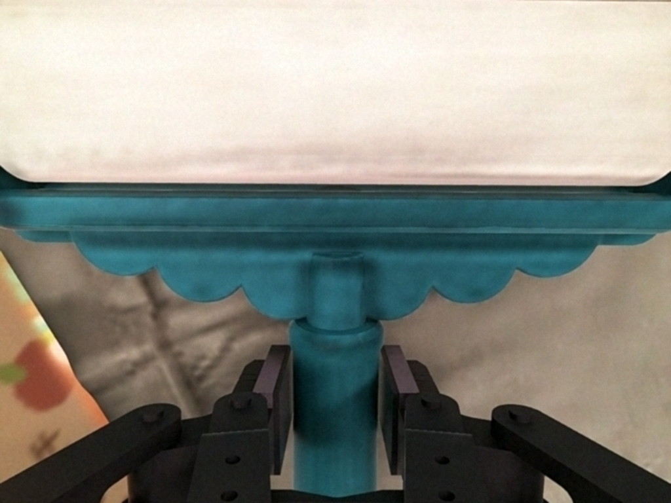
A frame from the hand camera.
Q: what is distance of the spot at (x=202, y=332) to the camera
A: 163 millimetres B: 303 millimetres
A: A: 163 millimetres
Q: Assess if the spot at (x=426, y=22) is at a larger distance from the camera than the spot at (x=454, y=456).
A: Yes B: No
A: A: Yes
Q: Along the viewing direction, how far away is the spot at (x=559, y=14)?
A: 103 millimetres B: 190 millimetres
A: A: 103 millimetres
